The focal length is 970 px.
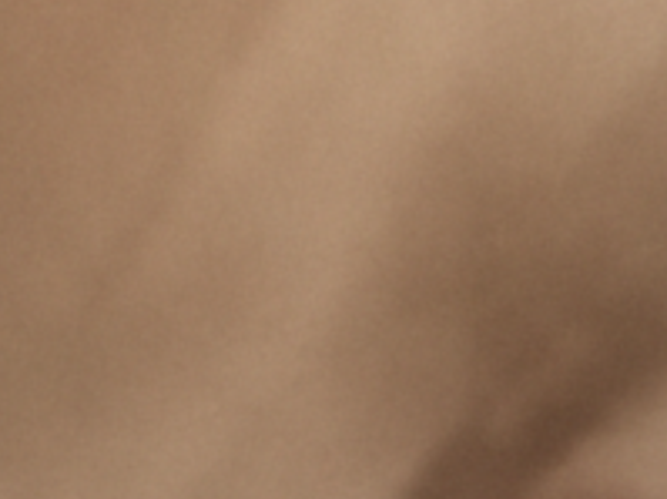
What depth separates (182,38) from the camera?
0.568ft

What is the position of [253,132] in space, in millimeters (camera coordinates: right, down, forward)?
(-12, -19, 169)

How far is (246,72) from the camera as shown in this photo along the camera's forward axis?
0.550 feet

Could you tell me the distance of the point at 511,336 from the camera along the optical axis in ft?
0.49

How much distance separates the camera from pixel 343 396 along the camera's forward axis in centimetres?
16.8

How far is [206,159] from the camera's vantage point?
0.17 metres

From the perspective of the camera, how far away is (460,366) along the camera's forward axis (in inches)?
6.13

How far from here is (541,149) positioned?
14.3cm

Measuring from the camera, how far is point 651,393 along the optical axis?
0.14m

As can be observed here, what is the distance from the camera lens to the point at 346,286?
0.16 meters
